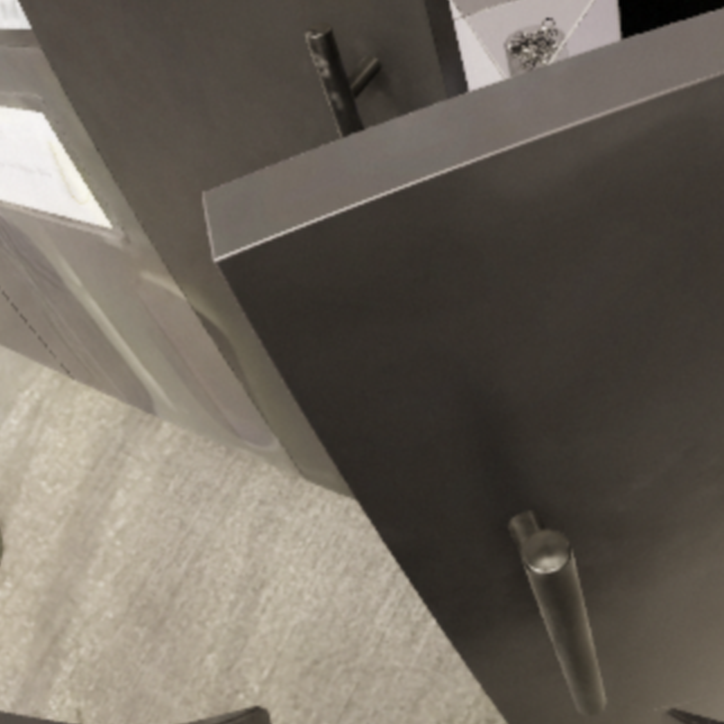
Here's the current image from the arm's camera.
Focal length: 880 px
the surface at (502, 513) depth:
9.4 inches
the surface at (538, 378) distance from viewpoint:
7.7 inches
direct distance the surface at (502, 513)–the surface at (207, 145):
14.4 inches
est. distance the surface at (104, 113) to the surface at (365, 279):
18.4 inches
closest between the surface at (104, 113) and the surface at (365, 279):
The surface at (365, 279)
